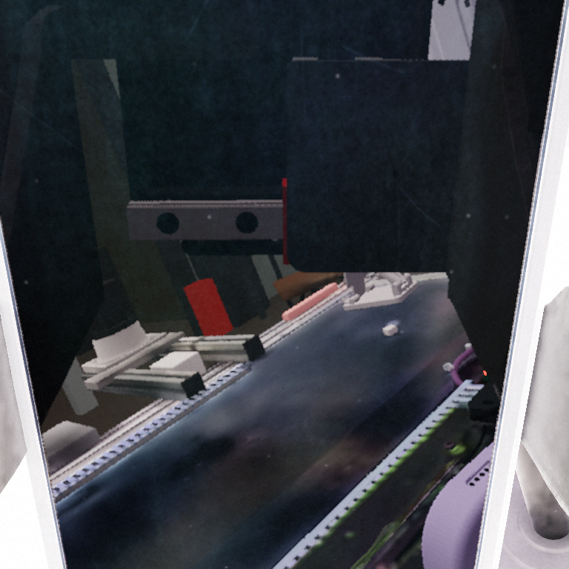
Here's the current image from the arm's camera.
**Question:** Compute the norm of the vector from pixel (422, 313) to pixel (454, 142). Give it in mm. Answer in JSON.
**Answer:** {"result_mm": 23}

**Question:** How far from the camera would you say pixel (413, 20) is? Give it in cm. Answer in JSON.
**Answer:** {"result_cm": 7.1}

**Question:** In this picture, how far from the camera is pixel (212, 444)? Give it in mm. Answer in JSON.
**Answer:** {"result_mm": 94}

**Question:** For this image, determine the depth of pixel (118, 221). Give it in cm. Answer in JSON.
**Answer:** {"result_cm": 8.0}

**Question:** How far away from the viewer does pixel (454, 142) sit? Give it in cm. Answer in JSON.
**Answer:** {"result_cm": 7.7}

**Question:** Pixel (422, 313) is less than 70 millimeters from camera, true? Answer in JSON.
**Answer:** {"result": false}

